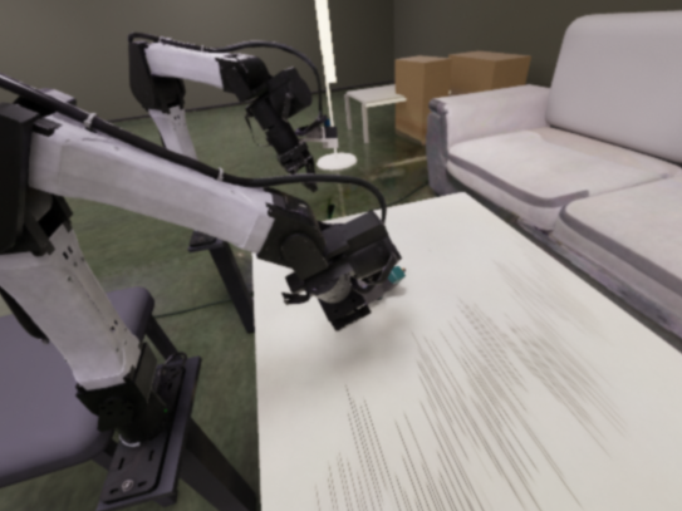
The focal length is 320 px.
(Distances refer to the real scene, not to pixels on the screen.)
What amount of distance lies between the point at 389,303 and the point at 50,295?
1.708 feet

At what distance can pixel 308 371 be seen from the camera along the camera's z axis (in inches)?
21.77

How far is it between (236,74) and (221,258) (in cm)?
57.9

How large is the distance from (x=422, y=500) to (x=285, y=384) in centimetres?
26.7

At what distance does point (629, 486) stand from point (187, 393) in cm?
64.2

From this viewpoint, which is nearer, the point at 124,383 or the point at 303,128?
the point at 124,383

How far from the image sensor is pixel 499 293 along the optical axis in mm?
648

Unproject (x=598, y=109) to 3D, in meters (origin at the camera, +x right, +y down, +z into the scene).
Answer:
(1.169, -0.653, 1.395)

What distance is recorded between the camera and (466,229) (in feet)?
2.81

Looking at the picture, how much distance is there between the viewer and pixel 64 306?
32.7cm

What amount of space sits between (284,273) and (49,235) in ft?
1.67

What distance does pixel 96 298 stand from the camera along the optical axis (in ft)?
1.16

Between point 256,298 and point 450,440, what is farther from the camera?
point 256,298

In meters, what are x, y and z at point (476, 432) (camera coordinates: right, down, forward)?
(0.198, 0.257, 0.432)

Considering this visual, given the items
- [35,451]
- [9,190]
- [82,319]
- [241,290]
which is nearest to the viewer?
[9,190]

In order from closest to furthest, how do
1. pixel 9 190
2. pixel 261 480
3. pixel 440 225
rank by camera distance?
1. pixel 9 190
2. pixel 261 480
3. pixel 440 225

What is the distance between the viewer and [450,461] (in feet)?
1.34

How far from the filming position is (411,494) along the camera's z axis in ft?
1.26

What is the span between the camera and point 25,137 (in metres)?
0.23

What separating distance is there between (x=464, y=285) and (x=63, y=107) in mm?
666

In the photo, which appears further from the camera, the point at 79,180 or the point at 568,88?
the point at 568,88

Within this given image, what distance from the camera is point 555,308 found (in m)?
0.60

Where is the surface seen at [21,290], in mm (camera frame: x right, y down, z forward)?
(-291, 34, 307)
